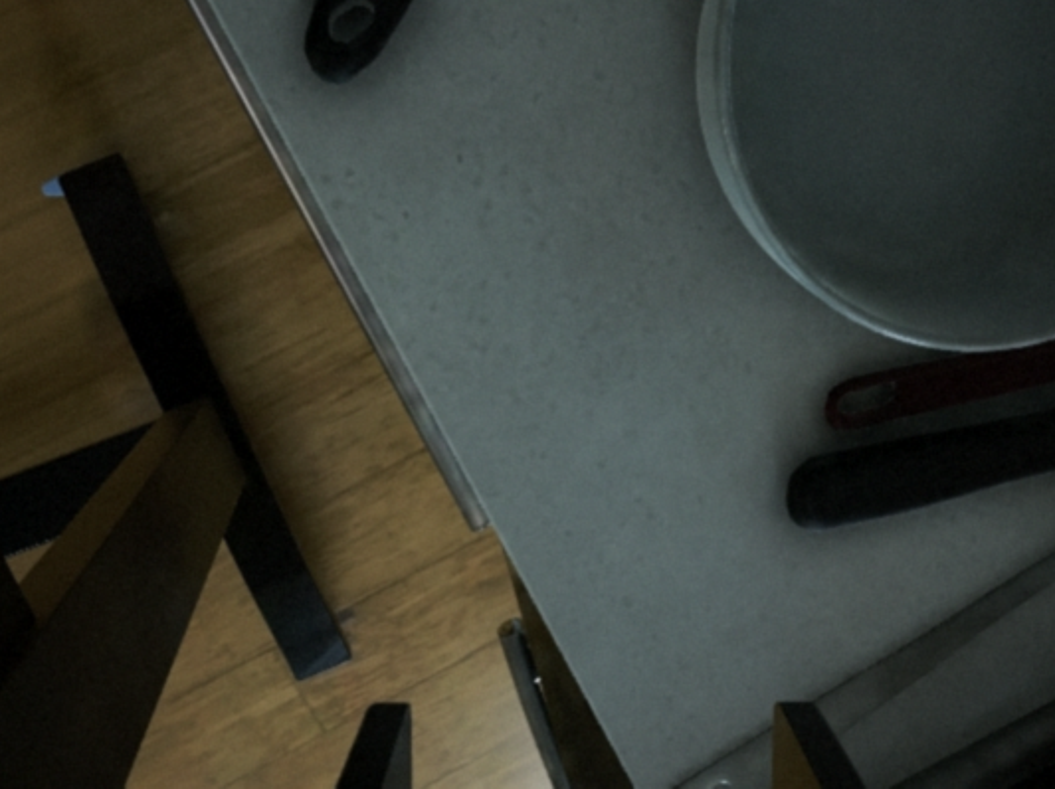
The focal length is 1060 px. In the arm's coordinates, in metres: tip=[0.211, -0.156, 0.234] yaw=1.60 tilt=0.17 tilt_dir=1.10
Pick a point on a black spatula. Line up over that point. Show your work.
Black spatula: at (317, 34)
Spot straight below the gripper: (480, 418)
Gap right in the picture ≈ -0.049 m
Gap up in the picture ≈ 0.128 m
Picture right, in the arm's axes = (cos(yaw), sin(yaw)) = (cos(1.60), sin(1.60)) = (-0.029, 1.000)
Picture up, in the arm's axes = (-sin(yaw), cos(yaw)) = (-1.000, -0.029)
Move = gap right * picture right + gap up * picture up = -0.049 * (-0.029, 1.000) + 0.128 * (-1.000, -0.029) = (-0.127, -0.053) m
New position = tip + move = (0.211, -0.156) + (-0.127, -0.053) = (0.084, -0.209) m
Distance to move = sqrt((-0.127)^2 + (-0.053)^2) = 0.138 m
Lined up before moving (within 0.02 m)? 0.138 >= 0.02, so no
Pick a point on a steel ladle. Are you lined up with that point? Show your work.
Steel ladle: at (842, 716)
Spot straight below the gripper: (480, 418)
Gap right in the picture ≈ 0.144 m
Gap up in the picture ≈ -0.130 m
Picture right, in the arm's axes = (cos(yaw), sin(yaw)) = (cos(1.60), sin(1.60)) = (-0.029, 1.000)
Picture up, in the arm's axes = (-sin(yaw), cos(yaw)) = (-1.000, -0.029)
Move = gap right * picture right + gap up * picture up = 0.144 * (-0.029, 1.000) + (-0.130) * (-1.000, -0.029) = (0.126, 0.148) m
New position = tip + move = (0.211, -0.156) + (0.126, 0.148) = (0.337, -0.008) m
Distance to move = sqrt(0.126^2 + 0.148^2) = 0.194 m
Lined up (within 0.02 m)? 0.194 >= 0.02, so no
